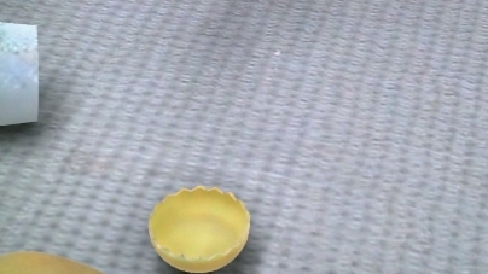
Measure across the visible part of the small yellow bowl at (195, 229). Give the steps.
True span ≈ 4.8 cm
Endpoints: (148, 229), (250, 229)
Span in pixels = 250 - 148 = 102 px
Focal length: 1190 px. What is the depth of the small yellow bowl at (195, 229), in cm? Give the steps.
Distance = focal length · true span / span in pixels = 1190 · 4.8 / 102 = 56.0 cm
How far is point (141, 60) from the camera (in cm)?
69.6
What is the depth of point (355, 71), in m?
0.69
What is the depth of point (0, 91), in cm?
61.0
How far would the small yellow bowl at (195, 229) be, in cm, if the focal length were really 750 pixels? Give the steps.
Distance = focal length · true span / span in pixels = 750 · 4.8 / 102 = 35.3 cm
